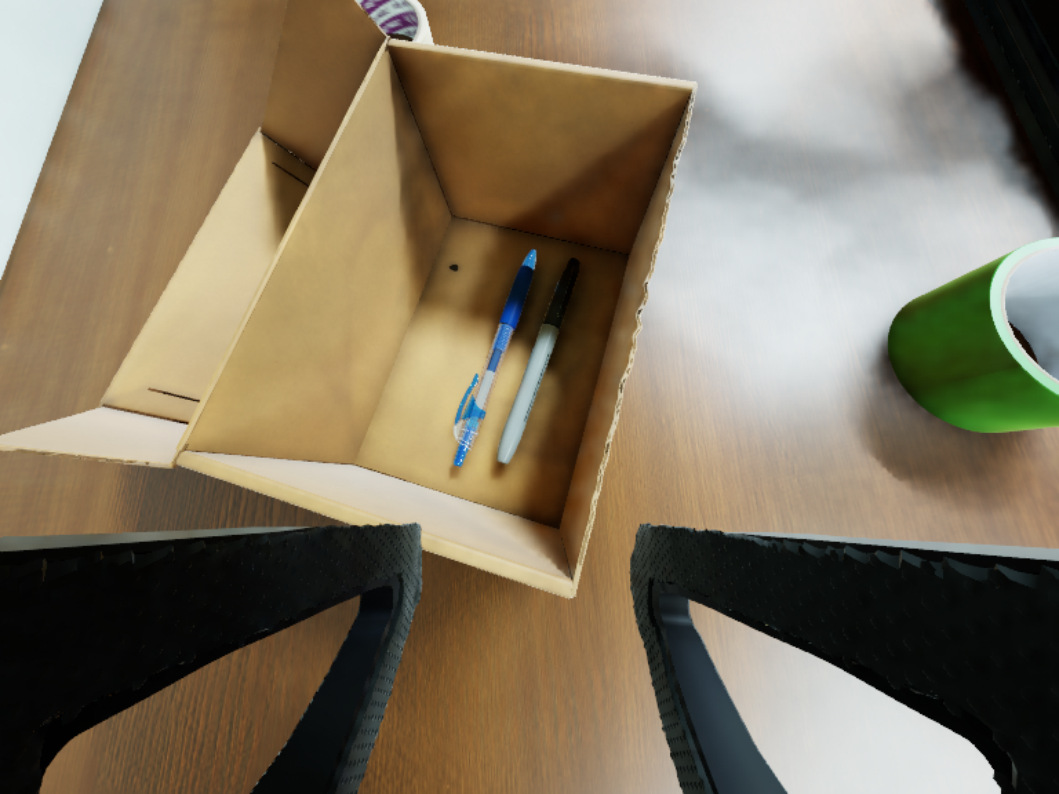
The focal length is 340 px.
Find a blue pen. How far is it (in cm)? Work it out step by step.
Location: (470, 423)
Edges: (453, 463), (527, 255)
Span in pixels = sqrt((527 - 453)^2 + (463 - 255)^2) = 221 px
Actual span: about 13.9 cm
Depth = focal length * actual span / span in pixels = 340 * 13.9 / 221 = 21.4 cm
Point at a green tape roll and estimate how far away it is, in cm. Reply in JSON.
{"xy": [994, 388], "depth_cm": 16.5}
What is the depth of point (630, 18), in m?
0.28
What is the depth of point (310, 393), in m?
0.16
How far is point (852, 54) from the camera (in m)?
0.26
